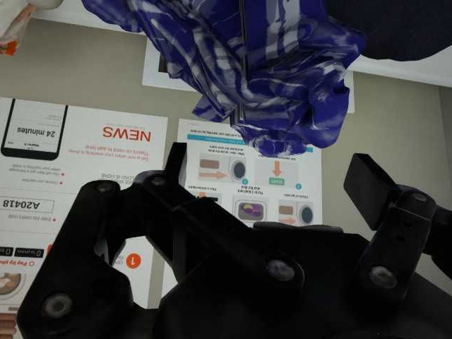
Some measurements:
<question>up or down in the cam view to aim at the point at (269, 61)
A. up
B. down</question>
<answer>A</answer>
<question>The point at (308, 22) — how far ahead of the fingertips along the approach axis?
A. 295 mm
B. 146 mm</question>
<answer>B</answer>
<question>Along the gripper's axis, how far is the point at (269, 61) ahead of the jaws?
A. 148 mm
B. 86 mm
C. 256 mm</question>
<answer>A</answer>
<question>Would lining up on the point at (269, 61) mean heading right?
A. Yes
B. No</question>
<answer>A</answer>
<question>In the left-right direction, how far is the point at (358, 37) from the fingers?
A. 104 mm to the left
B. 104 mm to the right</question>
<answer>B</answer>
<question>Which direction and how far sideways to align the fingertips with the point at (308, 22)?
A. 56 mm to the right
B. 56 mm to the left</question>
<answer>A</answer>
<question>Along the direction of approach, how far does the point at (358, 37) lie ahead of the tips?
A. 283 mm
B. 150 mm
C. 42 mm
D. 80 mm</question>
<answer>B</answer>
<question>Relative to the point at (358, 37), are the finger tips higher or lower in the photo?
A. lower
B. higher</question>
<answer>A</answer>
